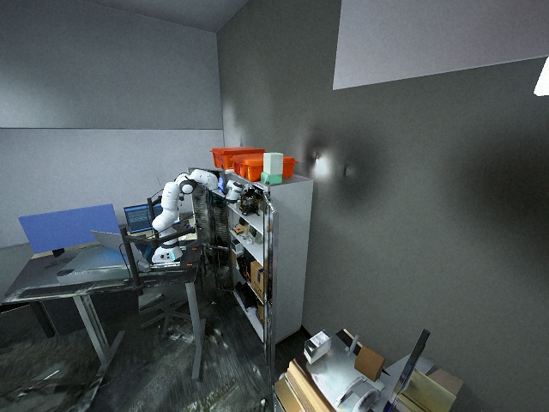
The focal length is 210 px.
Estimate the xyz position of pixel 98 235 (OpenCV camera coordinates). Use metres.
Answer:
(-1.389, 0.233, 1.648)

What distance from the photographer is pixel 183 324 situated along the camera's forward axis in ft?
8.047

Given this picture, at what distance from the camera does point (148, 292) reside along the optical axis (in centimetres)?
225.4

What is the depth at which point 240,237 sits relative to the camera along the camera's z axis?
227.9 cm

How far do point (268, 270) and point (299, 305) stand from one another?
878mm

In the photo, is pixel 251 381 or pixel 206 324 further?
pixel 206 324

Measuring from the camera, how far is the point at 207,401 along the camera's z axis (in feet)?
5.846

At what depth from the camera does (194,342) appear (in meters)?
2.254

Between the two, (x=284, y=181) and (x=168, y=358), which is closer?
(x=284, y=181)

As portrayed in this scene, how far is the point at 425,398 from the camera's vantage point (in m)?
0.707

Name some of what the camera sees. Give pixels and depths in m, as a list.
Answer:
- orange case (252, 165): 1.474 m
- cabinet door (268, 293): 1.563 m

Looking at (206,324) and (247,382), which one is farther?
(206,324)

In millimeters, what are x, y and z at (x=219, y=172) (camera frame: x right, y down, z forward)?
(-571, -350, 2160)

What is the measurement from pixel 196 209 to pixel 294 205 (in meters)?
1.296

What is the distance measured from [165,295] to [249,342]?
103.0cm

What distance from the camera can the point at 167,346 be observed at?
2.214 m

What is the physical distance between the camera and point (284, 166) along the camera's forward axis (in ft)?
5.341

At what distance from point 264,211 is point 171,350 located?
1.885 meters
